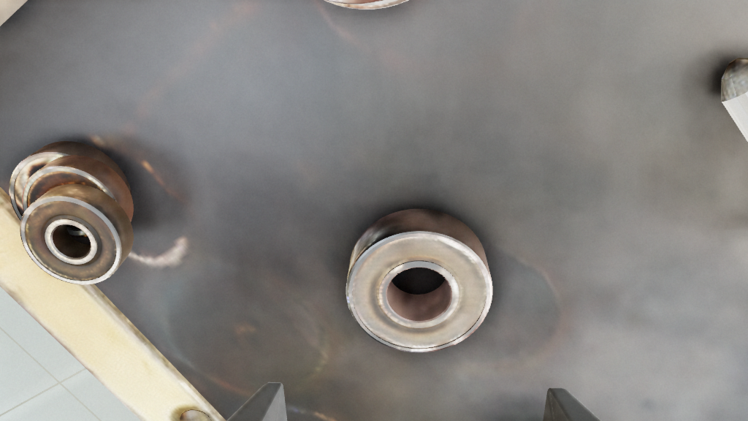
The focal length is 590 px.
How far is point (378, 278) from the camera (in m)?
0.139
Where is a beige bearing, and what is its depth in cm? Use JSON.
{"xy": [453, 299], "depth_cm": 14.0}
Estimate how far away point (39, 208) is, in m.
0.124
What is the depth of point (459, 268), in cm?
13.6
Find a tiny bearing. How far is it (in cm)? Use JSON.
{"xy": [69, 256], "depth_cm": 12.9}
